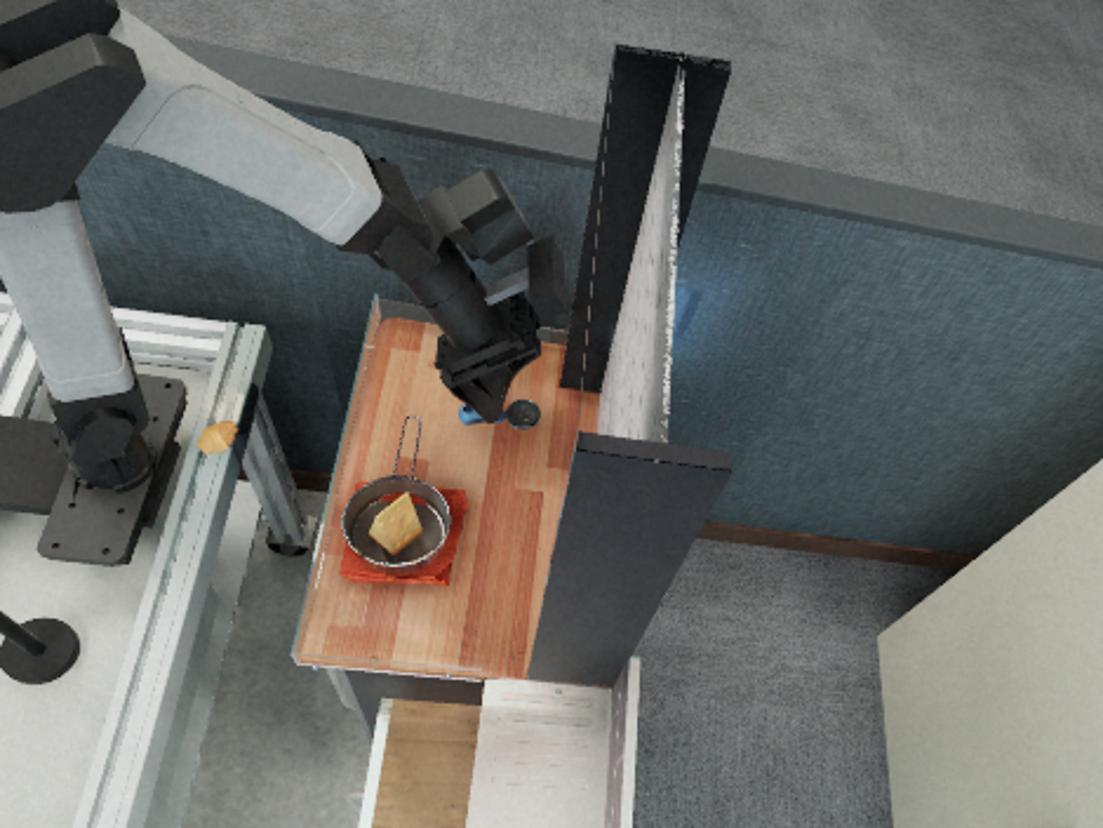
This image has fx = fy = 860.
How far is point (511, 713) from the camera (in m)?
0.796
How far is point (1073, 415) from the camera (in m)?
1.202
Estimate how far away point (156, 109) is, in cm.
50.6
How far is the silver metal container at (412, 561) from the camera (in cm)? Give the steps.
True size ≈ 8.5 cm
Edge pixels: (376, 479), (448, 531)
Size in pixels = √((448 − 376)² + (531 − 479)²) = 89 px
Distance from the camera = focal length × true size ÷ size in pixels = 860 × 8.5 ÷ 89 = 82.1 cm
